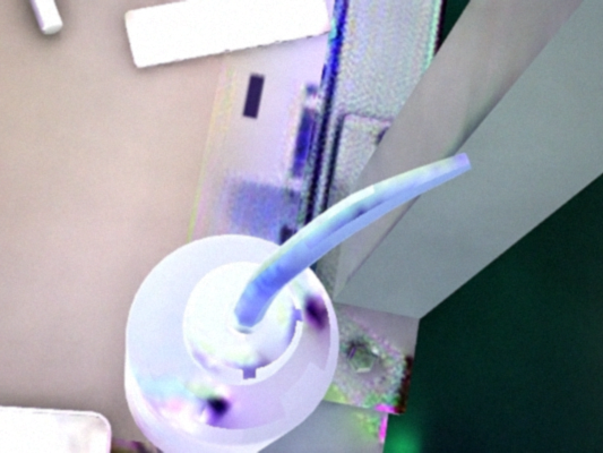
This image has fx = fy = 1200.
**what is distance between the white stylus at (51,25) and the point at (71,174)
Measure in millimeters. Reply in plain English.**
I get 56 mm.

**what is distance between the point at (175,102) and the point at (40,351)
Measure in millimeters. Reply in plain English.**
I get 105 mm.

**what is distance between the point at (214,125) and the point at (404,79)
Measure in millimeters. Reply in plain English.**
I get 76 mm.

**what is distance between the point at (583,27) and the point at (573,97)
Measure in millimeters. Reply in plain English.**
I get 30 mm.

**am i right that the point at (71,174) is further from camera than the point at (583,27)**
yes

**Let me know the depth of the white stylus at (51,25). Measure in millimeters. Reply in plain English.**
That's 442 mm.

